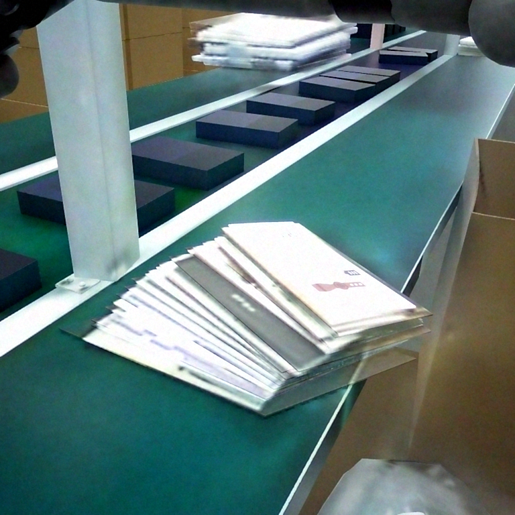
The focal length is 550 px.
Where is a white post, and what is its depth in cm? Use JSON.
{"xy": [74, 91], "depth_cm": 47.2}
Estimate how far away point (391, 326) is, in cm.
46.6
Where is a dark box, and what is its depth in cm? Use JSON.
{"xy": [281, 127], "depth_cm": 102.1}
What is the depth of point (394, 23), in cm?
19.0
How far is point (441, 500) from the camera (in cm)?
62.3
